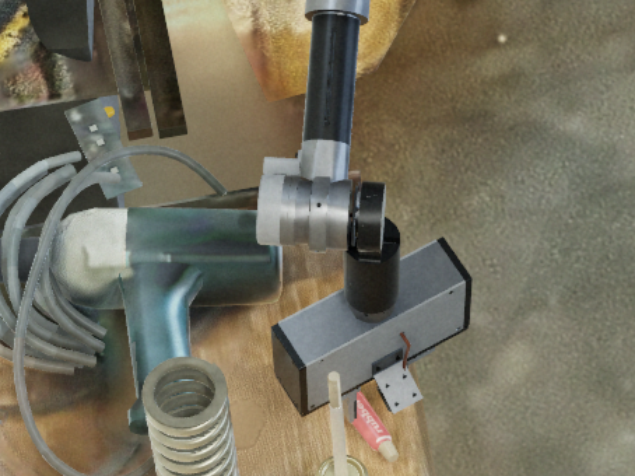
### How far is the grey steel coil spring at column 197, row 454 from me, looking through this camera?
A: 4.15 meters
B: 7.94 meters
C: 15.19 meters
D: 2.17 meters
D

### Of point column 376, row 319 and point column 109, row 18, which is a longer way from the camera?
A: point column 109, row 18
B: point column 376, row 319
A

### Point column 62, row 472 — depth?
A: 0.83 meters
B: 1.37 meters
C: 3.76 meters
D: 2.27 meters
D

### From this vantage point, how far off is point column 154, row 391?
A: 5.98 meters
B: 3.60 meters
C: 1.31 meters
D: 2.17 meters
D

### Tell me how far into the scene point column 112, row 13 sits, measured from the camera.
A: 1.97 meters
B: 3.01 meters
B

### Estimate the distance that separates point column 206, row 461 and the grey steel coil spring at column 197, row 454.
0.02 meters.

